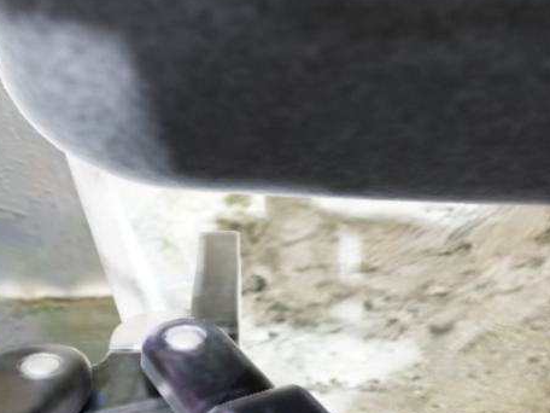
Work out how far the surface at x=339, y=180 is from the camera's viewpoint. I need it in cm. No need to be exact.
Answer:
12 cm
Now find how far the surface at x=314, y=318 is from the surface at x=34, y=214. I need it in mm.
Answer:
1537 mm
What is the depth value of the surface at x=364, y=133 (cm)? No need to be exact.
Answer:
12 cm
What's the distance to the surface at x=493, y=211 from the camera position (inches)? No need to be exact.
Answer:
9 in
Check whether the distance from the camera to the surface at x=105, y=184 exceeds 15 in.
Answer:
Nope
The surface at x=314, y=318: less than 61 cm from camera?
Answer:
Yep
